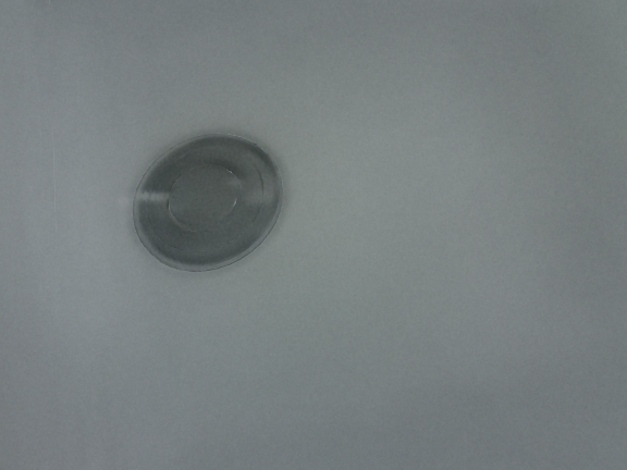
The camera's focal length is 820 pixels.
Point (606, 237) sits 13 inches from the camera.
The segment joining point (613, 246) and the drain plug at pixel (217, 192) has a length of 6 inches.
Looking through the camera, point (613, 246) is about 13 inches away.
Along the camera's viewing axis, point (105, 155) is 15 inches out.
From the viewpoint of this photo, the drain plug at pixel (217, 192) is 14 inches away.
